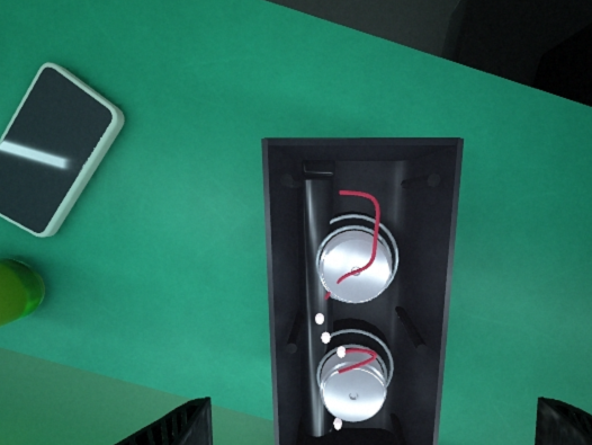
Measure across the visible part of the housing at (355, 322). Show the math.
Actual size ≈ 9.3 cm
Opposite edges: (269, 322), (447, 322)
Size in pixels = 447 − 269 = 178 px
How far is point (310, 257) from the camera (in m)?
0.16
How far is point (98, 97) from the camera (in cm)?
21.8
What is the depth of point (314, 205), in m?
0.16
